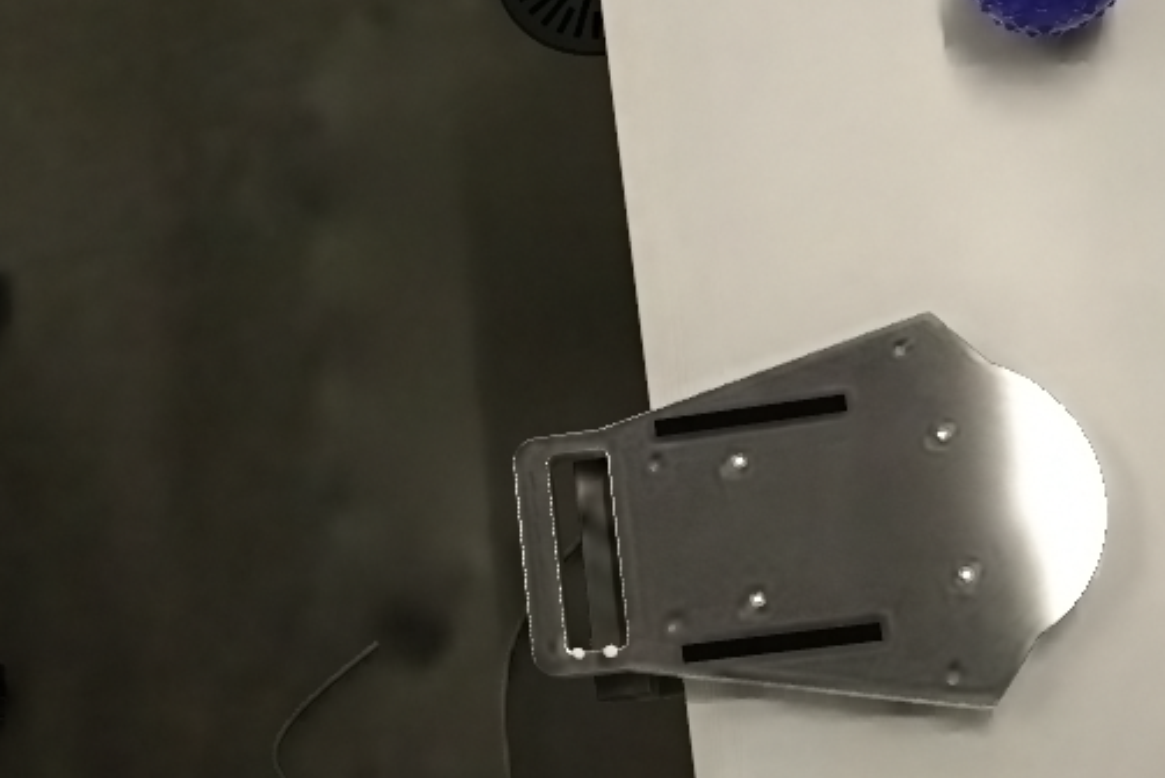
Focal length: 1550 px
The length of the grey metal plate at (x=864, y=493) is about twenty-eight centimetres.
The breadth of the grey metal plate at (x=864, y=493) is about seventeen centimetres.
